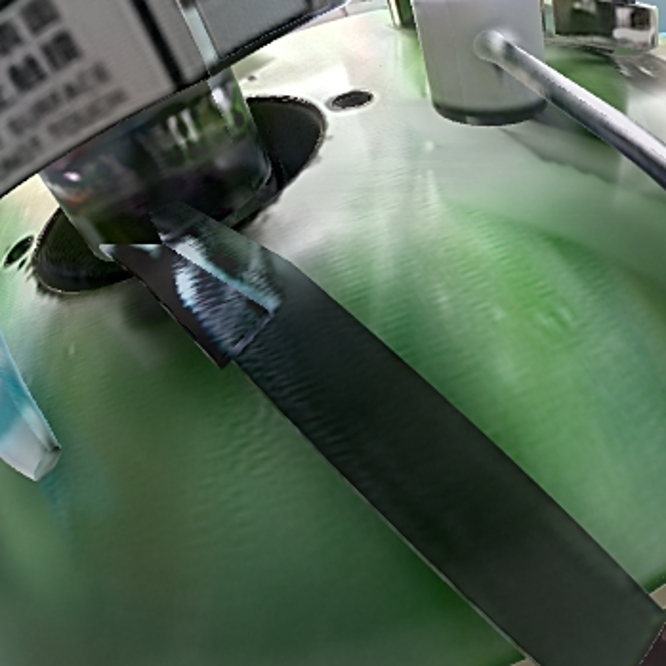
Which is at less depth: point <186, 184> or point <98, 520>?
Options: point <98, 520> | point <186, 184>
point <98, 520>
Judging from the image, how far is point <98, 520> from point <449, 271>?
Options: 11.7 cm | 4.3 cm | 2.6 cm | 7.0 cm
7.0 cm
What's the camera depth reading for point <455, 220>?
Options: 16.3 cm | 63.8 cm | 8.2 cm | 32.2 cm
8.2 cm
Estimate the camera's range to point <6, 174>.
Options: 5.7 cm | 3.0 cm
5.7 cm
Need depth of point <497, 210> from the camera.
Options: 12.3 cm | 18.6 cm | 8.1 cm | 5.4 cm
8.1 cm
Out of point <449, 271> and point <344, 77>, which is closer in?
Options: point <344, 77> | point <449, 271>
point <449, 271>
